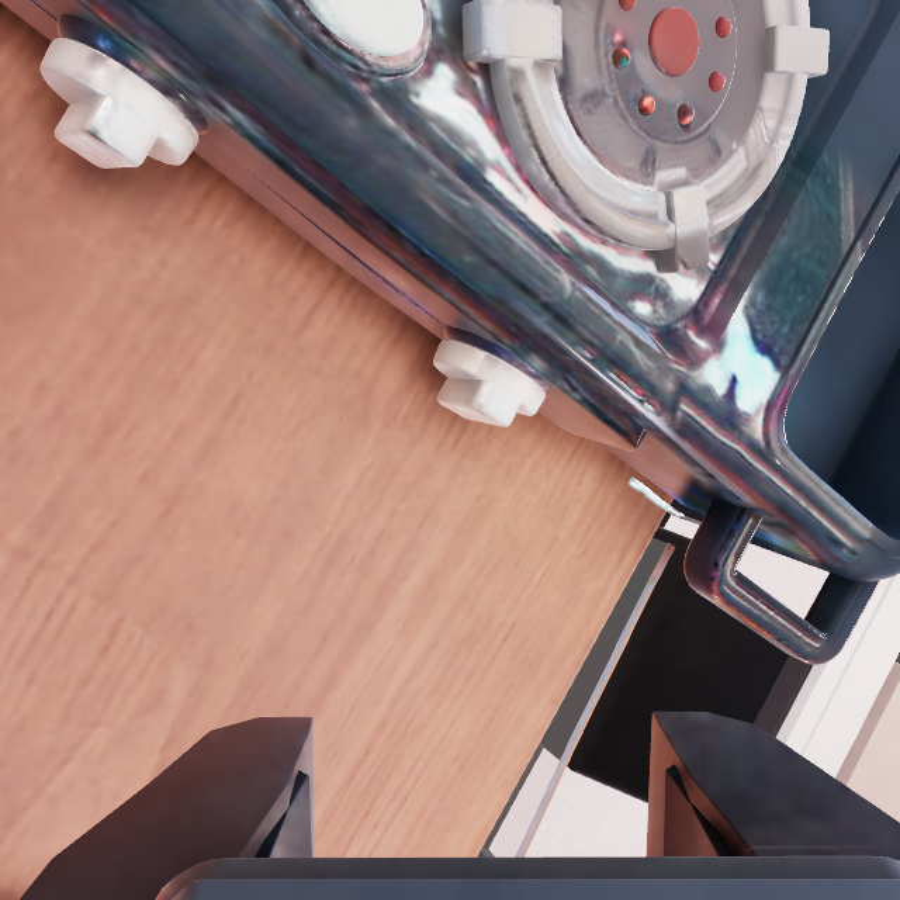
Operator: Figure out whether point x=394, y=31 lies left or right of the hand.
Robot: left
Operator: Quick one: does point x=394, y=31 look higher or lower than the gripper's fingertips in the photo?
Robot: higher
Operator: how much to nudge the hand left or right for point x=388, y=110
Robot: left: 14 millimeters
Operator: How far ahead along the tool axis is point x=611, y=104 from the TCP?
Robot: 88 millimeters
